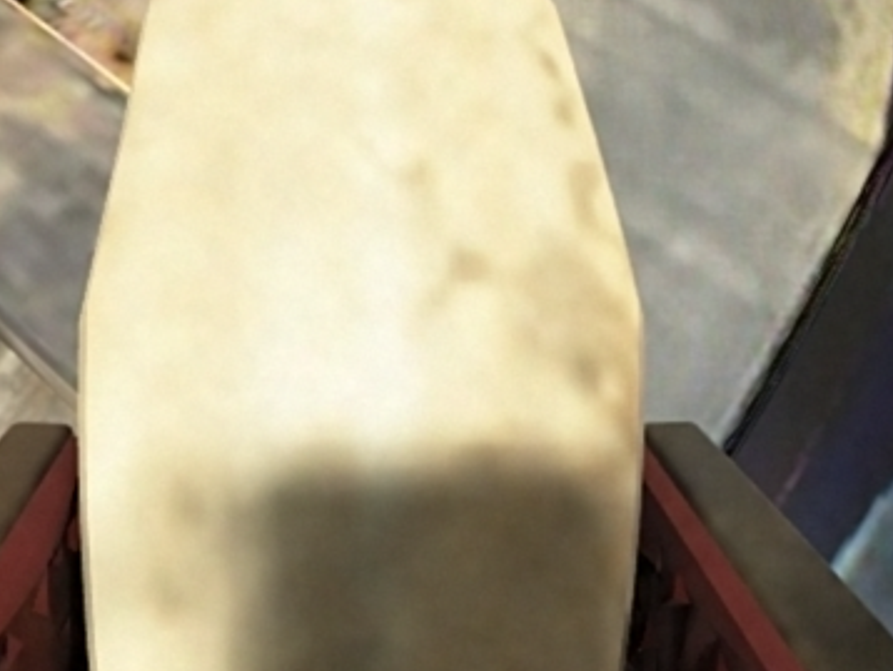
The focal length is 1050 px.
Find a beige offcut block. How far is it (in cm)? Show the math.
Position in the image: (342, 372)
Endpoints: (77, 416), (643, 416)
Apparent size = 643 − 77 = 566 px
Physical size ≈ 3.9 cm
Depth = focal length × physical size / apparent size = 1050 × 3.9 / 566 = 7.2 cm
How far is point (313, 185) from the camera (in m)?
0.08
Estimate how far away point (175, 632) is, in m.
0.06
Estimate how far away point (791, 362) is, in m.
0.15
